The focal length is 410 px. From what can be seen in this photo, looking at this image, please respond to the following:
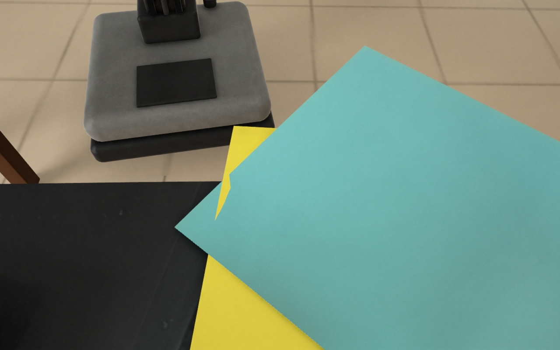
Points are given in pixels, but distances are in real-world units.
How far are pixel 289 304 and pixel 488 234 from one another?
4.82 inches

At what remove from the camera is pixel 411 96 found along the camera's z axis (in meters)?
0.299

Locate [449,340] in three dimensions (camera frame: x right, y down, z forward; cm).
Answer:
(8.4, 8.2, 20.2)

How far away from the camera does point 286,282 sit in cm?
21.7

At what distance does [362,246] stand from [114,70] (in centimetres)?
102.8

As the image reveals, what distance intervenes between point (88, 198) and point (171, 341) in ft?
0.341

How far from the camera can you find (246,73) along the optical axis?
3.553 ft

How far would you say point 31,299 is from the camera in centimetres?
21.5

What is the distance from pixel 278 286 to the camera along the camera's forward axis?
216mm

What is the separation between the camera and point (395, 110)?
29.1 centimetres

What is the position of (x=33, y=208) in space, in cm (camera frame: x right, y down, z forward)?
(-14.8, 2.0, 24.5)

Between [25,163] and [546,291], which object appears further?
[25,163]

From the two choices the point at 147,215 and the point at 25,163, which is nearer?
the point at 147,215

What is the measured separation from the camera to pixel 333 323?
206 mm

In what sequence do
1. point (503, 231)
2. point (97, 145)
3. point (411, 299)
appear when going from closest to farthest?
1. point (411, 299)
2. point (503, 231)
3. point (97, 145)

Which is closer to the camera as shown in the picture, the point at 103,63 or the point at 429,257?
the point at 429,257

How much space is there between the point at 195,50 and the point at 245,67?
0.155 meters

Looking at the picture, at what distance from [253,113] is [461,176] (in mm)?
823

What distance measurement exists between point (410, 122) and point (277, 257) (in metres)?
0.137

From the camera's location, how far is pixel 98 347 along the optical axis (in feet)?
0.663

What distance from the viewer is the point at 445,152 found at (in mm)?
270

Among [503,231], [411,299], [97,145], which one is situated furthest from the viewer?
[97,145]

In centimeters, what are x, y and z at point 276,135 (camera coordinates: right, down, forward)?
(-0.2, -2.7, 27.6)
